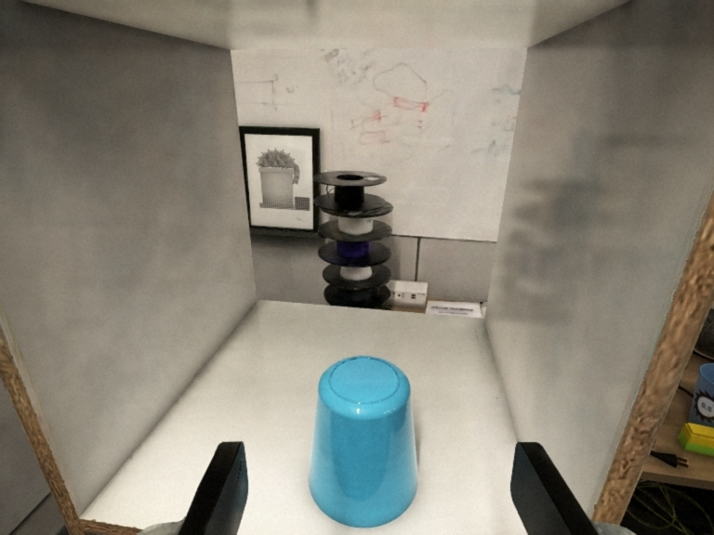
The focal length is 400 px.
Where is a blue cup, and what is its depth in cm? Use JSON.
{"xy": [361, 425], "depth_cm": 22.6}
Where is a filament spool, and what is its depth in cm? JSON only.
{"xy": [344, 196], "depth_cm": 106.5}
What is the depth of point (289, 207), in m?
1.313
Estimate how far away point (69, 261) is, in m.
0.232
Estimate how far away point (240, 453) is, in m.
0.120
